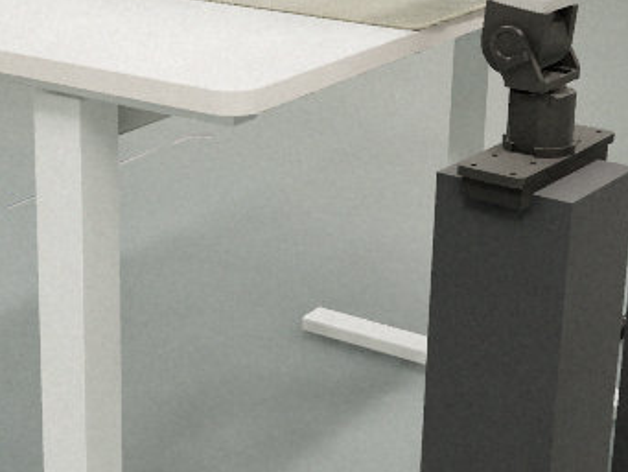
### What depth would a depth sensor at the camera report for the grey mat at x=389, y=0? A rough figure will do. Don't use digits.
one hundred fifty-four centimetres

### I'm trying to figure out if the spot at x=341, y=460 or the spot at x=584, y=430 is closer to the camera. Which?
the spot at x=584, y=430

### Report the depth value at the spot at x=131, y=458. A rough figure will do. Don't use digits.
two hundred five centimetres

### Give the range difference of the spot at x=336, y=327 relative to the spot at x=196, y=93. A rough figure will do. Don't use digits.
one hundred twenty-four centimetres

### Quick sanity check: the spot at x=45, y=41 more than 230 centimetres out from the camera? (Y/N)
N

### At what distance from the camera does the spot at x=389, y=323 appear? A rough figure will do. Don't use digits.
two hundred fifty-two centimetres

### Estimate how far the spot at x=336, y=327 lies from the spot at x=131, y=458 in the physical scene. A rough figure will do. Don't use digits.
fifty-one centimetres

